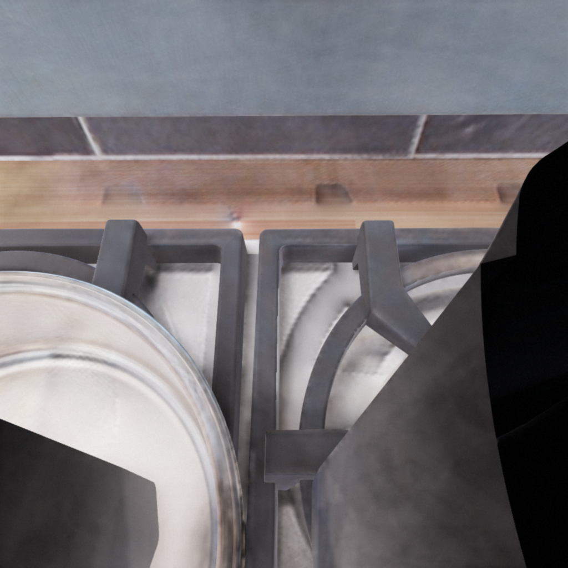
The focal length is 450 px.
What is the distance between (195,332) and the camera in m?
0.136

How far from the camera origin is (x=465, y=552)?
1.8cm

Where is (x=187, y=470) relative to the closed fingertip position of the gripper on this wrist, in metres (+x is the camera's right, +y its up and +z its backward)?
(-0.012, -0.002, -0.020)

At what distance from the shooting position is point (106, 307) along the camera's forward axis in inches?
3.42

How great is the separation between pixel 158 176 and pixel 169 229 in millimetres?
49

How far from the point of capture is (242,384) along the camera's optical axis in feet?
0.421

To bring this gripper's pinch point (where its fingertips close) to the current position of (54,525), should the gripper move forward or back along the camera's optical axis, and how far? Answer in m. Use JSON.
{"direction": "back", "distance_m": 0.034}

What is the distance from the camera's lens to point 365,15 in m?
0.102

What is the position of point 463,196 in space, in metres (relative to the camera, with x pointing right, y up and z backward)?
(0.070, 0.034, -0.176)

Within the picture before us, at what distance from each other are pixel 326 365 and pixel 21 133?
14.8 centimetres

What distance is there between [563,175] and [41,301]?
97mm

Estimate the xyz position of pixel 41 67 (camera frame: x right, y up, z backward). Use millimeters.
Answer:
(-62, 55, -115)

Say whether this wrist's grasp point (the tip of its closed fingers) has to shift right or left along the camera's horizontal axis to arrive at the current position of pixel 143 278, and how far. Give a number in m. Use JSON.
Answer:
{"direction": "left", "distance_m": 0.036}

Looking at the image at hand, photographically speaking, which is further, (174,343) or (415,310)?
(415,310)

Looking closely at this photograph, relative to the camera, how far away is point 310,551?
0.356 feet

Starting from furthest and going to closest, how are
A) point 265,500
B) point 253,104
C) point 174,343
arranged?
point 253,104 > point 265,500 > point 174,343

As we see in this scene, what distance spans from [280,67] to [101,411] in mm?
95

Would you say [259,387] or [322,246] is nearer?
[259,387]

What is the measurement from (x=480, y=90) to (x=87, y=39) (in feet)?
0.330

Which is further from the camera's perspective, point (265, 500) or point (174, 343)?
point (265, 500)

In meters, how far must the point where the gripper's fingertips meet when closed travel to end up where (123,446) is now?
0.035

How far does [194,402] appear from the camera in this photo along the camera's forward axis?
78mm

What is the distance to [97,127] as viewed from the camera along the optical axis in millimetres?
171

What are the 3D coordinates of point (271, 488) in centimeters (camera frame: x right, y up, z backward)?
(-0.3, -4.8, -10.6)

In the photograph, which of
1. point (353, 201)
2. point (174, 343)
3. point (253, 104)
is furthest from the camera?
point (353, 201)

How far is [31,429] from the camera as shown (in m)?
0.103

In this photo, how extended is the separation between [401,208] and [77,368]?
4.90 inches
